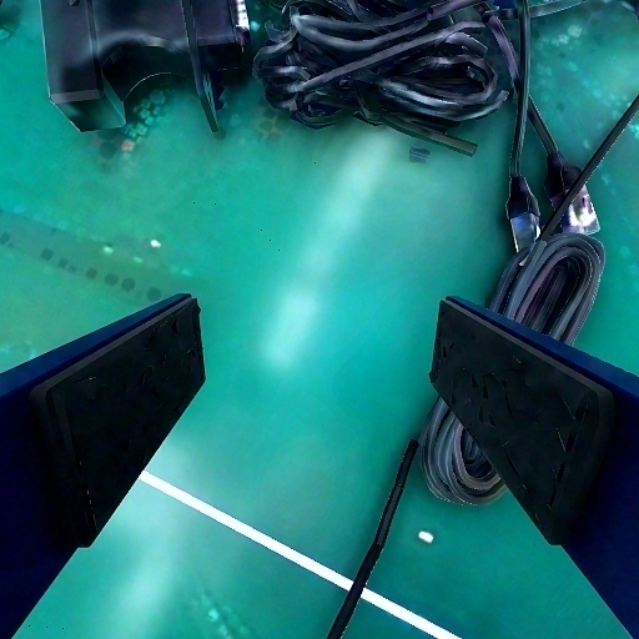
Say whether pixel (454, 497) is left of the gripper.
no
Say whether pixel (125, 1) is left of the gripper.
yes
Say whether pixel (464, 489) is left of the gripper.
no
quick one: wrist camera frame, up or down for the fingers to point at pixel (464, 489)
down
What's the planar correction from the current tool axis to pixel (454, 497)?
right by 5.3 cm; down by 6.9 cm
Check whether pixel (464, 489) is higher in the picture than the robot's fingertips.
no
